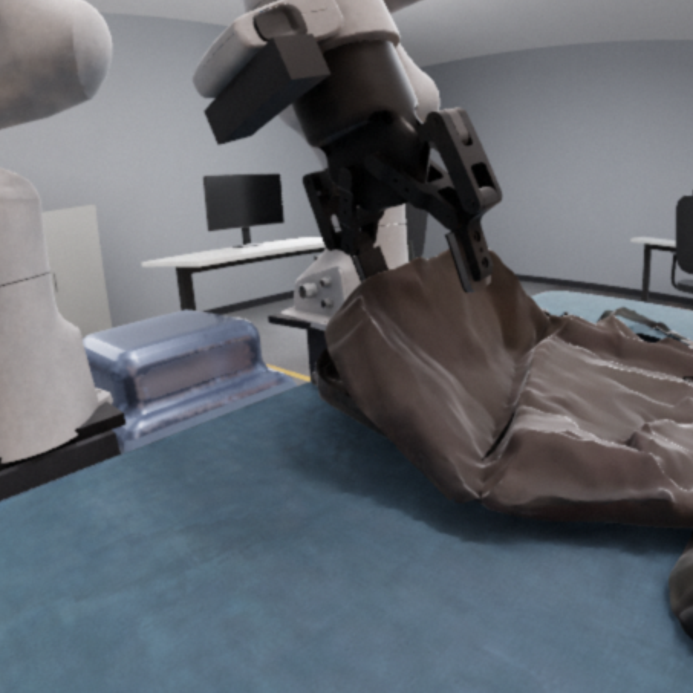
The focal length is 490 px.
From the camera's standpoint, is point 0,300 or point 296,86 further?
point 0,300

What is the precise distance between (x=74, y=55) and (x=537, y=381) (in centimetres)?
43.5

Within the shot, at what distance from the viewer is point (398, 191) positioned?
27.5 cm

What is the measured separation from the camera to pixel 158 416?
536 mm

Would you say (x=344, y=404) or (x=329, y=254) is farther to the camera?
(x=329, y=254)

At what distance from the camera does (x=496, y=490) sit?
0.748ft

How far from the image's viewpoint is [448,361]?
339 mm

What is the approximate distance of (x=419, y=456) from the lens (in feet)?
0.83

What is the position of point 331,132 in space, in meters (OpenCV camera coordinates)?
(-0.008, -0.125, 0.267)

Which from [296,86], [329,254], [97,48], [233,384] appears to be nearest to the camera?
[296,86]

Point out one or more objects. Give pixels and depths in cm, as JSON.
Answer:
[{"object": "dark backpack", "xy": [598, 395], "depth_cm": 35.1}]

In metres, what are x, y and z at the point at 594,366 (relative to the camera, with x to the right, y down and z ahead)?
(0.220, 0.014, 0.395)

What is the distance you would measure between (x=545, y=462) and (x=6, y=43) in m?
0.46

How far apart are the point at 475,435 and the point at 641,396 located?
17.8cm

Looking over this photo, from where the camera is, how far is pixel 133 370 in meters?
0.53

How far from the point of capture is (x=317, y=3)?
8.88 inches

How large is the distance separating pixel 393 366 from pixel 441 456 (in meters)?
0.06

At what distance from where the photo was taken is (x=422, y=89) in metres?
0.63
